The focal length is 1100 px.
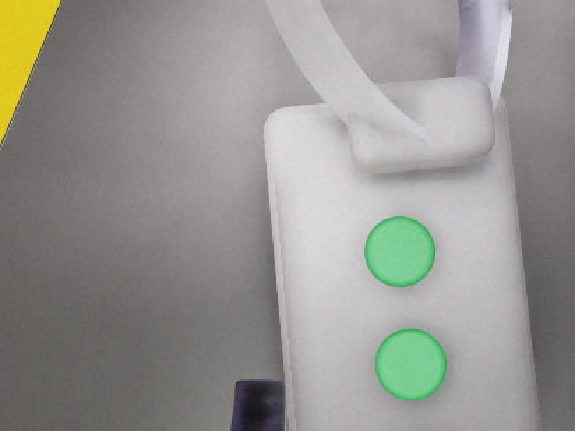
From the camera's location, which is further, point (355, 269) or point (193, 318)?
point (193, 318)

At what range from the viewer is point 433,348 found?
21.1cm

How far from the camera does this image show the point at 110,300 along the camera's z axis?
252mm

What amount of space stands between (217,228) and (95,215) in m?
0.028

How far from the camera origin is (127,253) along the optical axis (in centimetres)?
25.3

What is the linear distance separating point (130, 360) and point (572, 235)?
0.343 ft

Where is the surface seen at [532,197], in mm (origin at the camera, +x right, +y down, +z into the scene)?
(56, -4, 251)

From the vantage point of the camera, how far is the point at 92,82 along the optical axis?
258 mm

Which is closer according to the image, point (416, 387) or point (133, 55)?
point (416, 387)

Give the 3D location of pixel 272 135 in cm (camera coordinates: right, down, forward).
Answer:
(-0.3, -1.6, 22.1)

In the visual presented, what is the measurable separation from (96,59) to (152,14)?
0.017 metres

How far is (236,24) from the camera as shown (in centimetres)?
25.8

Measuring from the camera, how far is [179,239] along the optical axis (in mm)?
253

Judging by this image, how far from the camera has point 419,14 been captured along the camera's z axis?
0.256 metres

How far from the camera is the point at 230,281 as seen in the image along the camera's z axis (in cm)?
25.2

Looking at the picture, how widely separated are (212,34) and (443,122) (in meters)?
0.074
